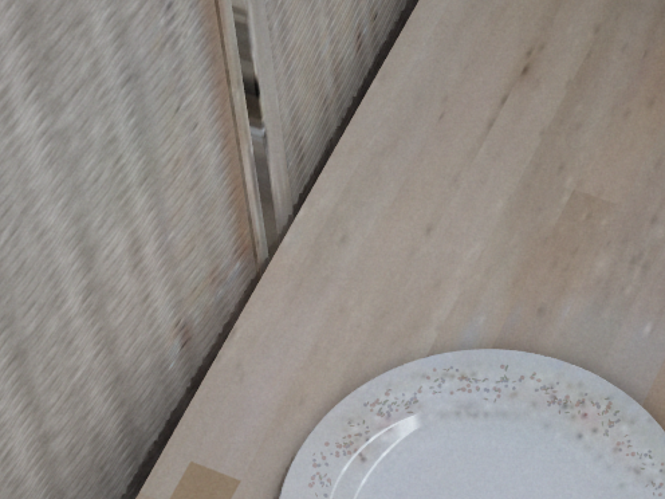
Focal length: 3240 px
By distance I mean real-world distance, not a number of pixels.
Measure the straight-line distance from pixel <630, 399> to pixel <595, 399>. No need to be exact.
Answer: Approx. 2 centimeters
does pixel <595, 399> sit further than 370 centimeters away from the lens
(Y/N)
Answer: N
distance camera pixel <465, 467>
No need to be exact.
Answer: Approx. 198 centimeters
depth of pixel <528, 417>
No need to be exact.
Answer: Approx. 199 centimeters
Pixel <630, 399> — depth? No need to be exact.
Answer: Approx. 198 centimeters
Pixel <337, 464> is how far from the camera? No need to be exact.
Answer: Approx. 197 centimeters
